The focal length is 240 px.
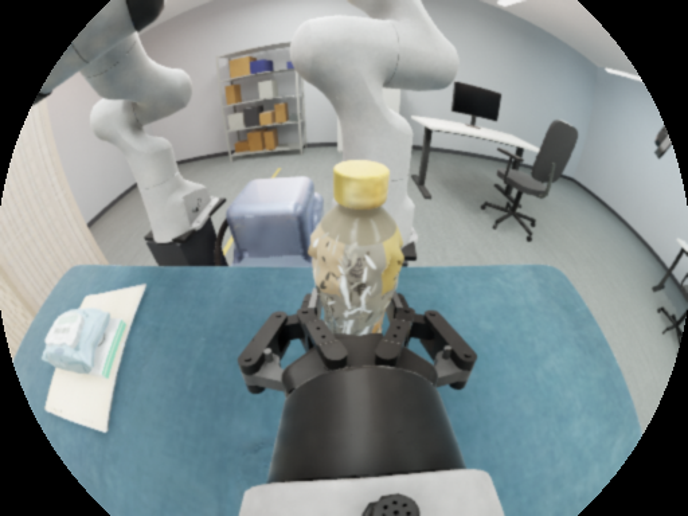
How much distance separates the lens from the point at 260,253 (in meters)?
0.60

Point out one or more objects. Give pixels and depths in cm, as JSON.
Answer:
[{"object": "notepad", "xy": [112, 303], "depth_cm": 31.4}, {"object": "plastic drink bottle", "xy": [360, 298], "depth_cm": 14.8}]

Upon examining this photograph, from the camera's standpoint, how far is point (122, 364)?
0.766 feet

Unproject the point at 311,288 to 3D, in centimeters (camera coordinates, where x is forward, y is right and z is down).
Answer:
(37.1, -5.2, 4.7)

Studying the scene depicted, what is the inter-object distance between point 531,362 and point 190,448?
46.0cm

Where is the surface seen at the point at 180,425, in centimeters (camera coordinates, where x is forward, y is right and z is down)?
(19.2, -19.8, 20.3)

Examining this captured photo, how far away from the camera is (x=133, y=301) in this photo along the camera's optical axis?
32.3 cm

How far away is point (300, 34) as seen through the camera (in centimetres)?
19.6

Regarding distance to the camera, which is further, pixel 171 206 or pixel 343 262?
pixel 171 206

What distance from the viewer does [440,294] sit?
1.170 ft

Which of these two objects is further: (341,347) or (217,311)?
(217,311)

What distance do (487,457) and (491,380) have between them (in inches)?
4.03

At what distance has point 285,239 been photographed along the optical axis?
0.57 metres

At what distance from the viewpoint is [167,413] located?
0.20 meters

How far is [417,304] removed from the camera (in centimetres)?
34.4

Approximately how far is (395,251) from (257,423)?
0.24 meters

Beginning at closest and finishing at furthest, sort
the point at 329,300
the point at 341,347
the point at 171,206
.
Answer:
the point at 341,347 < the point at 329,300 < the point at 171,206

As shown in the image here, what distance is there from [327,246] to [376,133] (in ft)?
0.76
